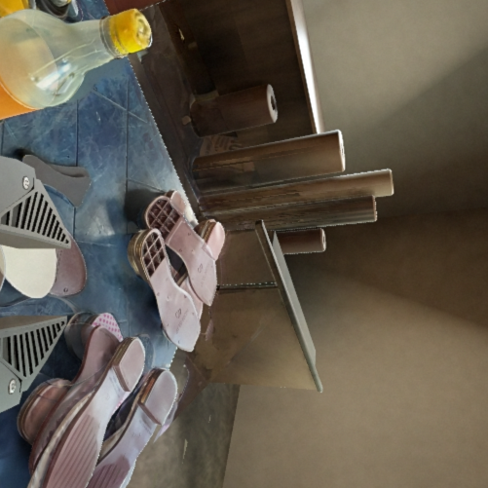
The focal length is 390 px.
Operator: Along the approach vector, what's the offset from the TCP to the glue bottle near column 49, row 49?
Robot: 0.130 m
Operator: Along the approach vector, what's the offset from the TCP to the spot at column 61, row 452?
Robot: 0.279 m
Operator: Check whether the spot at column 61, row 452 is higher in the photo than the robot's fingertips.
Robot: no
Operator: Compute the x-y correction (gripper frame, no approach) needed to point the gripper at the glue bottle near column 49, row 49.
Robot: 0.065 m left and 0.211 m up
